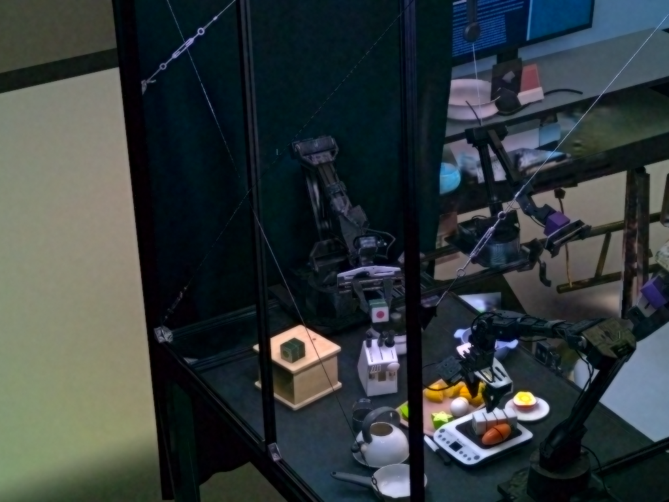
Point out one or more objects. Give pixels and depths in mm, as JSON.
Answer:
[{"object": "white knife block", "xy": [383, 378], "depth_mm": 3567}]

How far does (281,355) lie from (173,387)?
1.403ft

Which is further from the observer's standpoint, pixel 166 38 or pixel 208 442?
pixel 208 442

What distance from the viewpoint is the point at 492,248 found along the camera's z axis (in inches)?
160.44

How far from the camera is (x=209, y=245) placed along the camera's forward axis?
3.800m

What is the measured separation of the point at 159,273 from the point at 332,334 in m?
0.460

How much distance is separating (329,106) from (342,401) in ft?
2.513

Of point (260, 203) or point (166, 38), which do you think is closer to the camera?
point (260, 203)

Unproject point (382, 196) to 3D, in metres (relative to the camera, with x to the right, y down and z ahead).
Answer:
(0.127, -0.144, 4.028)

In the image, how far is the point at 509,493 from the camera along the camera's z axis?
124.23 inches

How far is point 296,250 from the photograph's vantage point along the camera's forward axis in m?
4.042

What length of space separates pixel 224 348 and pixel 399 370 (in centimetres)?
45.0

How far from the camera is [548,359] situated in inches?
143.71

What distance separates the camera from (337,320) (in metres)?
3.821

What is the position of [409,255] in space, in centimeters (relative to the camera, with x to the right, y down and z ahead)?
(12.7, 0.7, 256.6)

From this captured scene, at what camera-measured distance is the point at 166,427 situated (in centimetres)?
397.2

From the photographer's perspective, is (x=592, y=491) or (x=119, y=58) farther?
(x=119, y=58)

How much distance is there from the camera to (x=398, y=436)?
331.2 cm
